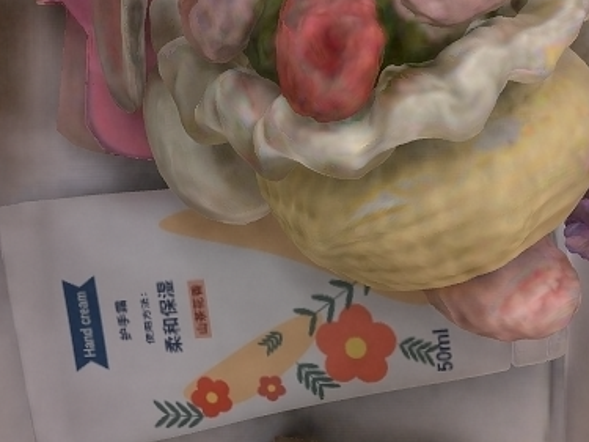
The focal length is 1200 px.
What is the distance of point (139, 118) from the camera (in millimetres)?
223

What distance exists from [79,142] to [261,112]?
87 mm

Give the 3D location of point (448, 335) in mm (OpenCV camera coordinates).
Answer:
(30, 22, 235)

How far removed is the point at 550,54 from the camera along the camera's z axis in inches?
6.15

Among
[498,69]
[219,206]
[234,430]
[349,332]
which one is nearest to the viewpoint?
[498,69]

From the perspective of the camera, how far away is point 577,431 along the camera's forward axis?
263 millimetres

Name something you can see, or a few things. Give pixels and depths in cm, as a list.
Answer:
- plush toy [428,40]: 15.9 cm

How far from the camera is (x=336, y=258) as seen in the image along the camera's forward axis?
18.1cm

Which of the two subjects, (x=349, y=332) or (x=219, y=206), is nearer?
(x=219, y=206)

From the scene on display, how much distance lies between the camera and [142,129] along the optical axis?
0.734ft

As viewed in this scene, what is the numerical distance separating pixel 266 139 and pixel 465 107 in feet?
0.089

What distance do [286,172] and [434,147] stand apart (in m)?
0.021

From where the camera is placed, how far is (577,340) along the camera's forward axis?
10.28 inches

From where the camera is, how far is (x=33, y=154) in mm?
248

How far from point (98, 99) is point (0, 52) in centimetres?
3.5

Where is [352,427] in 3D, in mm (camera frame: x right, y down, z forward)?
(13, 45, 266)

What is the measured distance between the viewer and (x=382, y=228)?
0.171 meters

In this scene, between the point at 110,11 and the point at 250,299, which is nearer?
the point at 110,11
